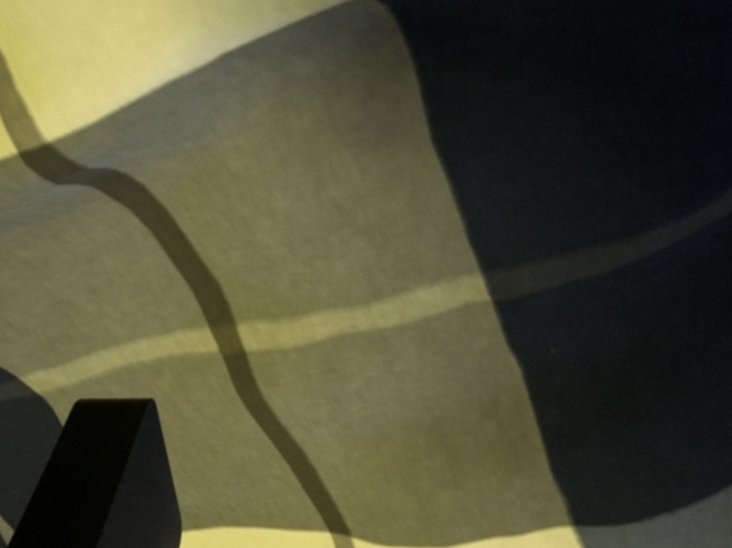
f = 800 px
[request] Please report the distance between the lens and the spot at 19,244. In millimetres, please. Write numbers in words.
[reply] Two hundred one millimetres.
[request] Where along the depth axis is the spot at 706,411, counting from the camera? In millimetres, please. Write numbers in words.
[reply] One hundred ninety millimetres.
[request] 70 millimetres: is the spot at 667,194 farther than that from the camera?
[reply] Yes.
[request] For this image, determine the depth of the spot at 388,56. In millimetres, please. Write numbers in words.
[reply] One hundred fifty-one millimetres.
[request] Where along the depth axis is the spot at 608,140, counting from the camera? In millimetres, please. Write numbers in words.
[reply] One hundred fifty-five millimetres.
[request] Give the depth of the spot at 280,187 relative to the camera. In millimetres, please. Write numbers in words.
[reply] One hundred seventy-one millimetres.
